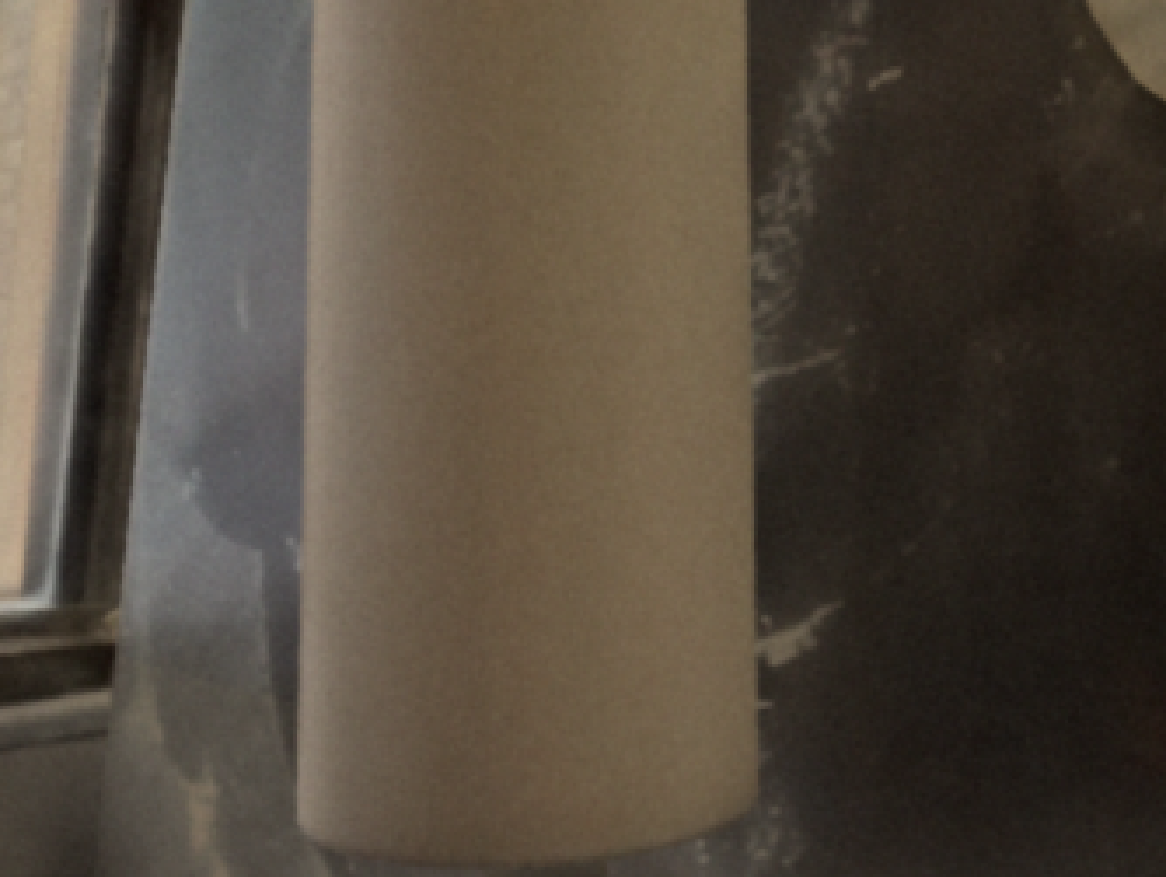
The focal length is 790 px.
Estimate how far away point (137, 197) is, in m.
0.41
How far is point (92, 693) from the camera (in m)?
0.38
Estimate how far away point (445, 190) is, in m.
0.13
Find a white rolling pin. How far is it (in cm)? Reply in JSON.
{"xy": [605, 445], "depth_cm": 12.9}
